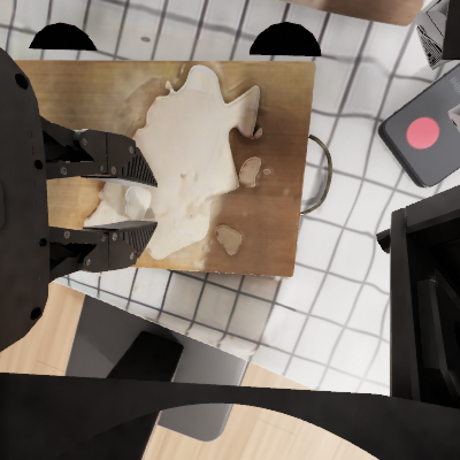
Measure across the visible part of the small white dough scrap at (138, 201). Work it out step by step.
Real span: about 3.1 cm
Edge pixels: (138, 186), (138, 220)
Apparent span = 220 - 186 = 34 px
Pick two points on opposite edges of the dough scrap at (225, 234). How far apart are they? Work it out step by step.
Real span: about 2.9 cm
Edge pixels: (217, 226), (239, 248)
Apparent span = sqrt((239 - 217)^2 + (248 - 226)^2) = 31 px
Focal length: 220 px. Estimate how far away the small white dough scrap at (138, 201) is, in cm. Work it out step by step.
Depth = focal length * real span / apparent span = 220 * 3.1 / 34 = 20.1 cm
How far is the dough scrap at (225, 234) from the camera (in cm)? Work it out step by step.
Depth = focal length * real span / apparent span = 220 * 2.9 / 31 = 20.6 cm
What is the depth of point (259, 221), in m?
0.208
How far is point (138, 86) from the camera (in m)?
0.203
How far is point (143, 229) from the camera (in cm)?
17.6
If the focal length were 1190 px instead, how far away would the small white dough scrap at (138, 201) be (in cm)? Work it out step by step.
Depth = focal length * real span / apparent span = 1190 * 3.1 / 34 = 108.5 cm
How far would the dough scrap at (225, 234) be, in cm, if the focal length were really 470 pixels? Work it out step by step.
Depth = focal length * real span / apparent span = 470 * 2.9 / 31 = 44.0 cm
